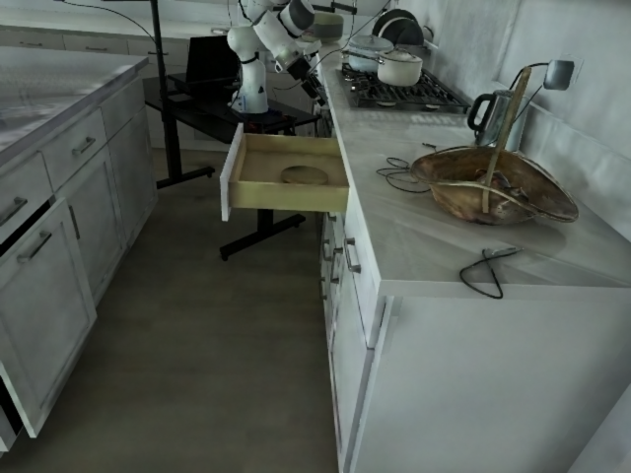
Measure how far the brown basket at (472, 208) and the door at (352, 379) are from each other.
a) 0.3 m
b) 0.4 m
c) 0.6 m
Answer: c
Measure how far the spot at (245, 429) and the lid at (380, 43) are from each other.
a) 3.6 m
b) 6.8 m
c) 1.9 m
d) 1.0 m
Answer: c
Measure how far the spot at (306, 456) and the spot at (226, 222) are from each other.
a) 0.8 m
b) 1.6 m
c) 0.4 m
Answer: b
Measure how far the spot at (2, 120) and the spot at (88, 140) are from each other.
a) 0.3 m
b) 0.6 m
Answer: a
